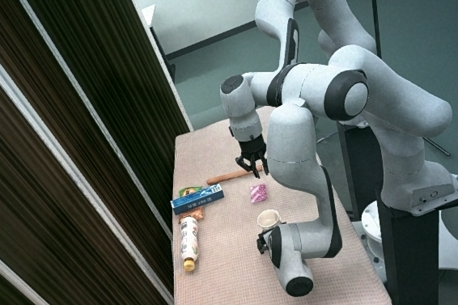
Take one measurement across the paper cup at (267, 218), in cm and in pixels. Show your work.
Physical size ≈ 7.0 cm
Endpoints: (260, 226), (275, 211)
Size in pixels = √((275 - 260)² + (226 - 211)²) = 21 px
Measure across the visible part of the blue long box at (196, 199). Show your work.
Physical size ≈ 21.1 cm
Endpoints: (172, 208), (222, 190)
Size in pixels = √((222 - 172)² + (208 - 190)²) = 53 px
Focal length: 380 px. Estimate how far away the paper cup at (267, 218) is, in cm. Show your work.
Depth = focal length × physical size / size in pixels = 380 × 7.0 / 21 = 126.7 cm
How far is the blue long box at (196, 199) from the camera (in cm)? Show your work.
Depth = focal length × physical size / size in pixels = 380 × 21.1 / 53 = 151.3 cm
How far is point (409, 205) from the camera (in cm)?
114.9
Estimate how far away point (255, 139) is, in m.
1.125
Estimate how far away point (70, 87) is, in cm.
166.9
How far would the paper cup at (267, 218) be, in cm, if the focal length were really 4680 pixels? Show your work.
Depth = focal length × physical size / size in pixels = 4680 × 7.0 / 21 = 1560.0 cm
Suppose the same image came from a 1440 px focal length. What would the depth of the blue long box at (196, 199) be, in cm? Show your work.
Depth = focal length × physical size / size in pixels = 1440 × 21.1 / 53 = 573.3 cm
